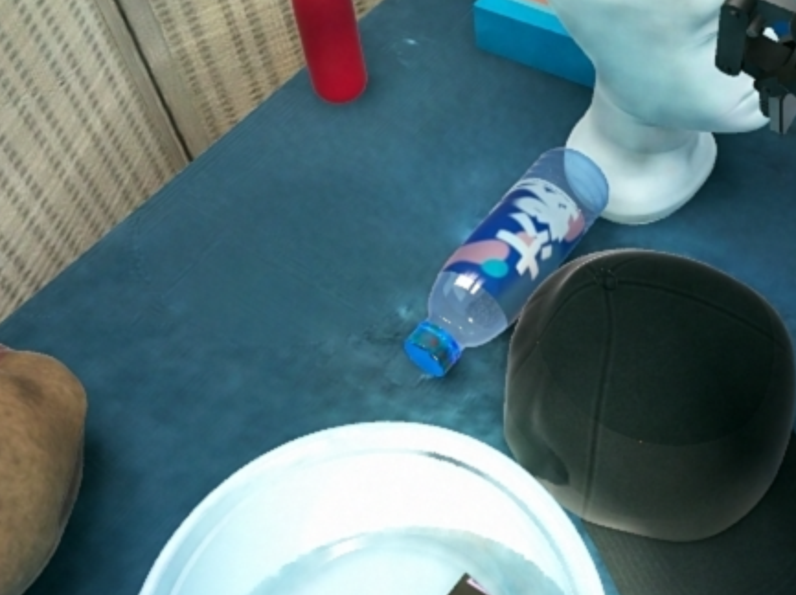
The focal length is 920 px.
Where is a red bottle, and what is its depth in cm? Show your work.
Position in the image: (328, 11)
Edges: (299, 39), (358, 27)
Size in the image = √((358 − 299)² + (39 − 27)²) = 60 px
Real size ≈ 5.3 cm
Distance from the camera = focal length × real size / size in the image = 920 × 5.3 / 60 = 81.3 cm
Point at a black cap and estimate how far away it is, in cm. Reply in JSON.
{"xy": [655, 461], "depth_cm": 53.3}
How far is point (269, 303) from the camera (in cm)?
74.8
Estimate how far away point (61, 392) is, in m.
0.582
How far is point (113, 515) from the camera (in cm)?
64.7
